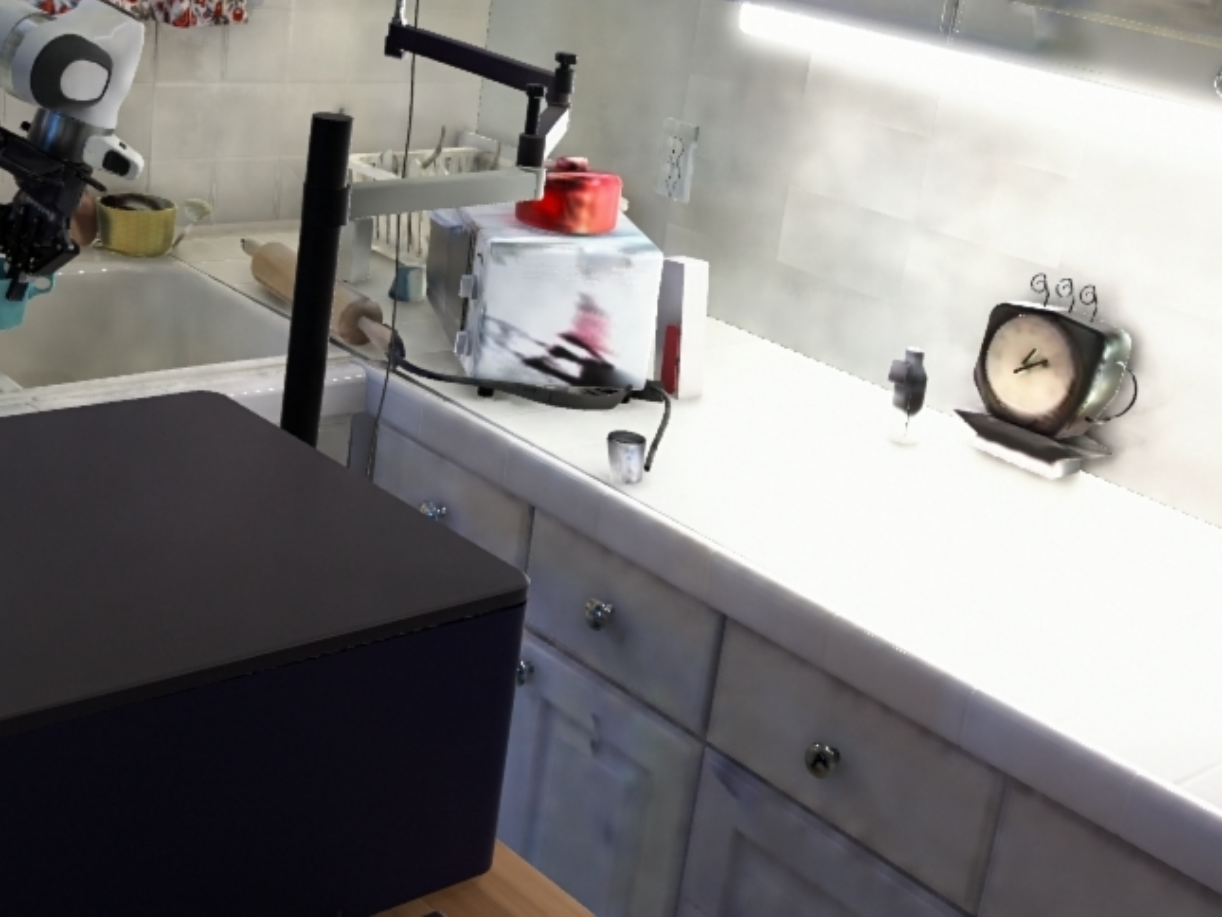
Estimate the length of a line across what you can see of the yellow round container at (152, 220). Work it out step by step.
Physical span ≈ 12.9 cm
Opposite edges: (98, 221), (190, 229)
Span in pixels = √((190 − 98)² + (229 − 221)²) = 92 px
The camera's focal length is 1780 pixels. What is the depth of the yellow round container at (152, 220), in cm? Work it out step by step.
Distance from the camera = focal length × physical span / span in pixels = 1780 × 12.9 / 92 = 249.6 cm
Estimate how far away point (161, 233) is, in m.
2.498
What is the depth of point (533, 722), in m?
2.013
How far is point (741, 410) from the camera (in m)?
2.200
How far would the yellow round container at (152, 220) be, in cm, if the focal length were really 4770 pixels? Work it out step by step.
Distance from the camera = focal length × physical span / span in pixels = 4770 × 12.9 / 92 = 668.8 cm
